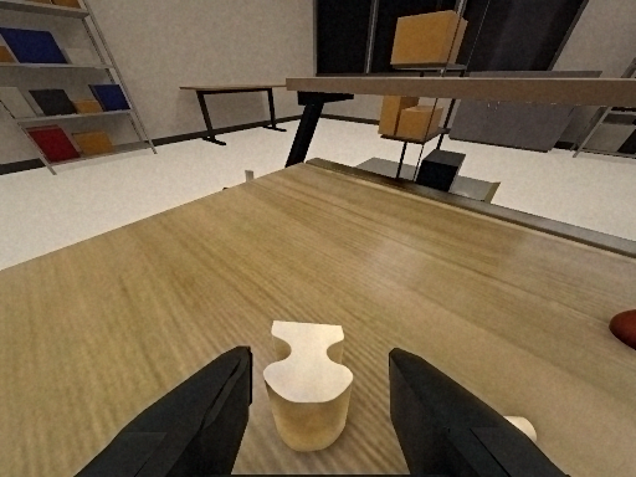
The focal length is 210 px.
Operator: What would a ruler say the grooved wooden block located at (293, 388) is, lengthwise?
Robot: ~2.2 inches
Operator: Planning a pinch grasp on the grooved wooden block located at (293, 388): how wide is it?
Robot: ~1.3 inches
